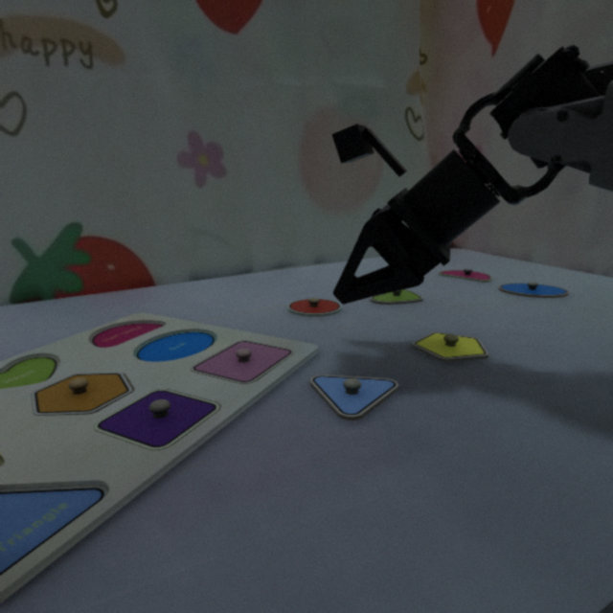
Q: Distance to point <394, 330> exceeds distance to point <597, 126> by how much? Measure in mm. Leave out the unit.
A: 191
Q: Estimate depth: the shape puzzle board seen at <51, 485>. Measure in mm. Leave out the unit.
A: 244
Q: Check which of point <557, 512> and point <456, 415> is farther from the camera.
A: point <456, 415>
